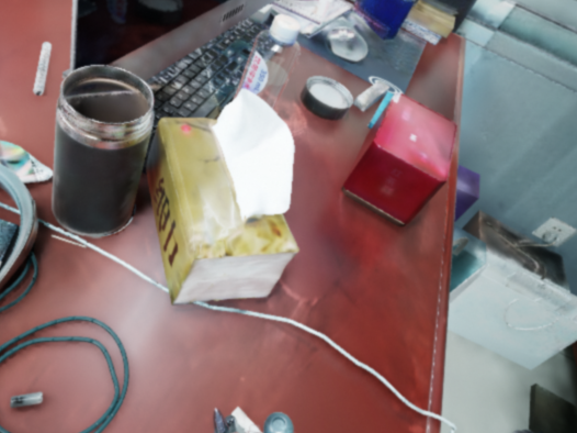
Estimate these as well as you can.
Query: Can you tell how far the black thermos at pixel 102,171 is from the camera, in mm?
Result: 395 millimetres
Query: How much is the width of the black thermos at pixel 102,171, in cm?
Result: 7.7 centimetres
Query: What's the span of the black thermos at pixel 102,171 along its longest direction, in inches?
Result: 6.6 inches
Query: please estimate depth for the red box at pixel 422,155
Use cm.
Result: 57.0 centimetres
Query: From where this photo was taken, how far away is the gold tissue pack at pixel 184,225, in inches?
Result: 15.7 inches
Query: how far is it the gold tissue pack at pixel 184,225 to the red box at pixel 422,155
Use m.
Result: 0.326 metres
